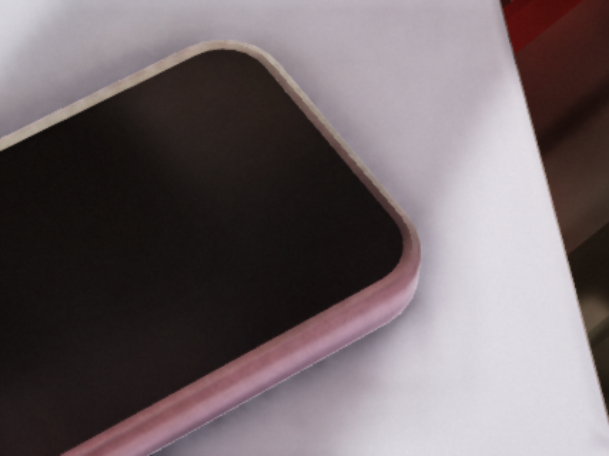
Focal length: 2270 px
- I need to know if the spot at (140, 198) is closer than 86 cm to the camera. Return a boolean.
- true
- Could you tell me how far apart the spot at (89, 419) and the spot at (244, 299) really are? A rough figure will do.
- roughly 4 cm
- How far off is the spot at (207, 374) from whoever took this picture? A rough figure will do.
- roughly 45 cm
- Please tell me the depth of the spot at (244, 201) as seen from the camera. A rough figure will do.
- roughly 48 cm
- Camera distance of the spot at (244, 299)? A rough figure will do.
- roughly 46 cm
- Where along the depth axis is the spot at (311, 183), counting from the camera? A rough figure will do.
- roughly 48 cm
